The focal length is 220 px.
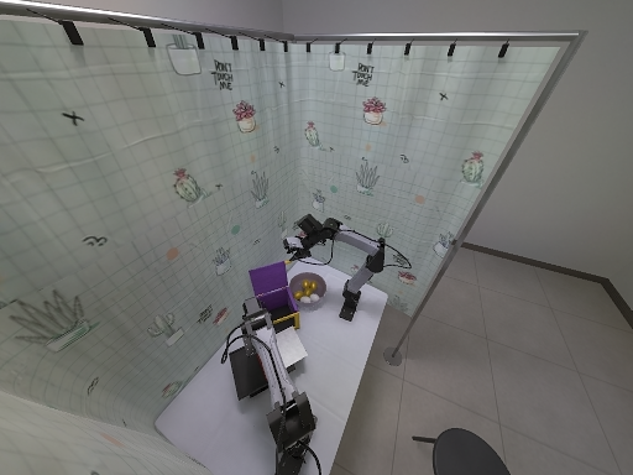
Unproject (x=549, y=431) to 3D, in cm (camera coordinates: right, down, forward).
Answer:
(147.3, 122.3, 138.7)

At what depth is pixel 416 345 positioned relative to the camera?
1.778 metres

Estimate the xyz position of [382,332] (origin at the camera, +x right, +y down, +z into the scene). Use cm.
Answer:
(56.0, 80.1, 186.0)

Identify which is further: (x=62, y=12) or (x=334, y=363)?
(x=334, y=363)

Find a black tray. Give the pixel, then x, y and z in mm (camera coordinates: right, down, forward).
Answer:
[246, 372], at (-271, 524, 850)

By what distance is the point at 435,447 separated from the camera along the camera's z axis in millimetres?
983

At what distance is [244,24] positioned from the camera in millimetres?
1740

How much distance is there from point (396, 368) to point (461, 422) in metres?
0.460

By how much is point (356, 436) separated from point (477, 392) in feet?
2.994

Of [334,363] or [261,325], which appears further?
[334,363]

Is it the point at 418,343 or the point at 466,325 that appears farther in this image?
the point at 466,325

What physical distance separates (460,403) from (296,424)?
1589 mm

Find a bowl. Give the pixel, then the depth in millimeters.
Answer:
(297, 286), 1286 millimeters

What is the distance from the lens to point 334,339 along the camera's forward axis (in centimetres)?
106.0

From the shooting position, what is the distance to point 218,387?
2.947ft

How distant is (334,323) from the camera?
1.123 metres

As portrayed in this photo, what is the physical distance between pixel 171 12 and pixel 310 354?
2.031 m

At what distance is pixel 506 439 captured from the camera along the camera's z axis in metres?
1.351

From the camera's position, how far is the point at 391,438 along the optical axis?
1345 millimetres
